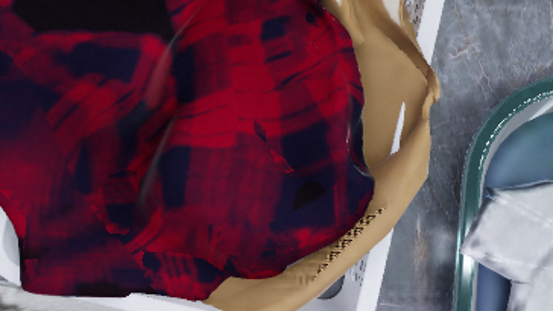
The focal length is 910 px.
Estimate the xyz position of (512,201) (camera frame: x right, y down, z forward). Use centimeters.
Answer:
(15.3, 2.9, 57.9)

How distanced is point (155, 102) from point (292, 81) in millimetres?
90

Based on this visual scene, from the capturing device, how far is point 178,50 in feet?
1.973

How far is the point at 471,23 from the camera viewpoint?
689 millimetres

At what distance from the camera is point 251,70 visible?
599 millimetres

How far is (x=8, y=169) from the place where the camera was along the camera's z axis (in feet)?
1.983

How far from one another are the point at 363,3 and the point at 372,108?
0.238ft

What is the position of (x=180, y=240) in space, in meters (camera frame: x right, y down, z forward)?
(-0.064, 0.056, 0.604)

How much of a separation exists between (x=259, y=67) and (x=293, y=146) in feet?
0.194

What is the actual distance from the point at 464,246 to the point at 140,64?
23.8 centimetres

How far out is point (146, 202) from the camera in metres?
0.602

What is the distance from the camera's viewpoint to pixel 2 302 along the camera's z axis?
0.749m

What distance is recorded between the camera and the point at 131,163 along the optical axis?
63.2cm

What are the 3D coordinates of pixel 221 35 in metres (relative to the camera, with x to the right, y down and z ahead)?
(-0.036, -0.079, 0.603)

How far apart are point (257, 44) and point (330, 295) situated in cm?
20.9

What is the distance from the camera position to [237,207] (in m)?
0.575

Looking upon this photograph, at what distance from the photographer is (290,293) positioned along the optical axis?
0.575m
